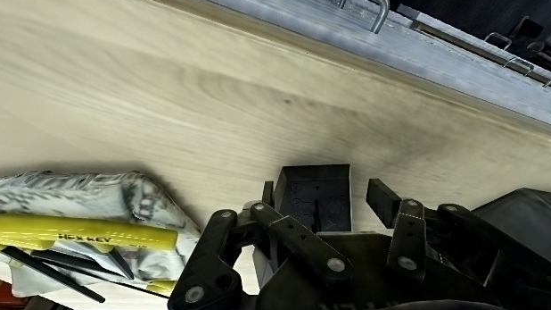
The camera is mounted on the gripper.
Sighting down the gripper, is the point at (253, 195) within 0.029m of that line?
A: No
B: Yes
A
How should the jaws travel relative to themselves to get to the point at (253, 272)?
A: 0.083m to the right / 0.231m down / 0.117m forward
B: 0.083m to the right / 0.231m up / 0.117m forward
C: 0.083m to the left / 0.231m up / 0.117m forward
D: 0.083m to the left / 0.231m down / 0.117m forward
D
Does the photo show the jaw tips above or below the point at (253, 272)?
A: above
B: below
A
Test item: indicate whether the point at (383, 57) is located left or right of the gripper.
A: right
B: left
A
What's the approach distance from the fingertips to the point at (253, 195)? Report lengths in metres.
0.018m
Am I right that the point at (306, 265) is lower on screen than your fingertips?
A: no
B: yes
B
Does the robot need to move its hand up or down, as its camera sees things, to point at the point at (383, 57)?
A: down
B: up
B
